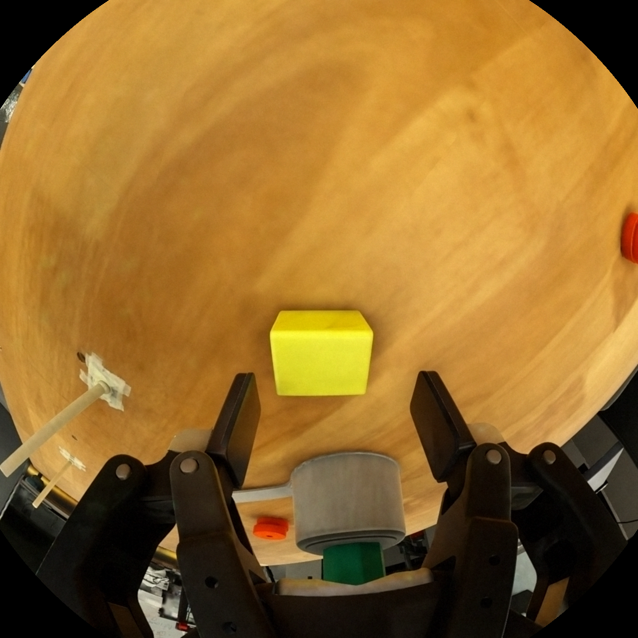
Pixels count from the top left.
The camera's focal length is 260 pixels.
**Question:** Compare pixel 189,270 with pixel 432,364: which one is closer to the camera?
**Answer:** pixel 189,270

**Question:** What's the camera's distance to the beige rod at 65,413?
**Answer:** approx. 96 mm

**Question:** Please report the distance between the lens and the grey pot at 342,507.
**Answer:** approx. 127 mm

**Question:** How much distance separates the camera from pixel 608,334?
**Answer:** approx. 124 mm

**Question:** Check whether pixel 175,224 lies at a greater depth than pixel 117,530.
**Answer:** yep

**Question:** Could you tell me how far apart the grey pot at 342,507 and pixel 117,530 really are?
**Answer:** approx. 123 mm

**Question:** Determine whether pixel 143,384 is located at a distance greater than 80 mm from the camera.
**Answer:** yep

